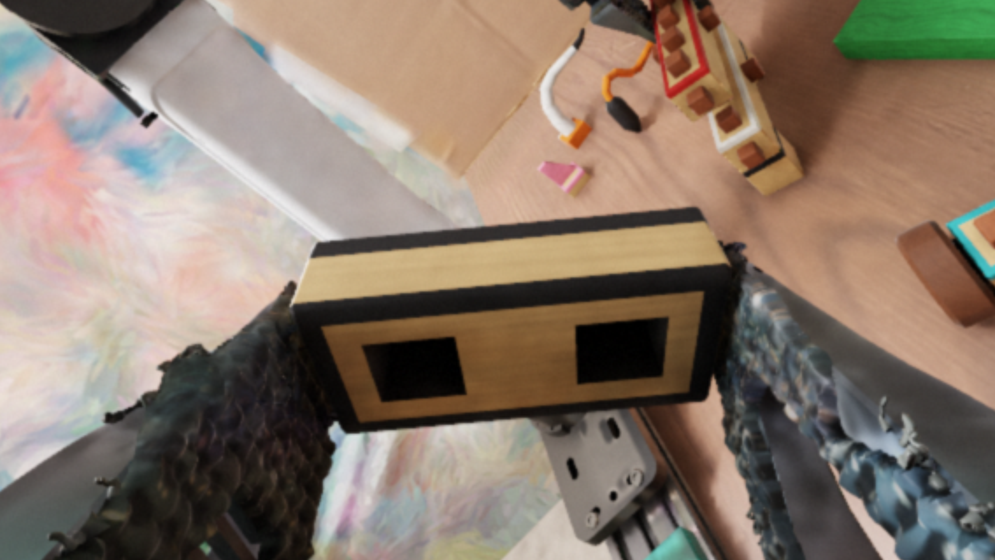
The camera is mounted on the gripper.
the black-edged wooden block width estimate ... 0.03 m.
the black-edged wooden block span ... 0.06 m.
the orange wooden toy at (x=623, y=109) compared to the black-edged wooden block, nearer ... The black-edged wooden block.
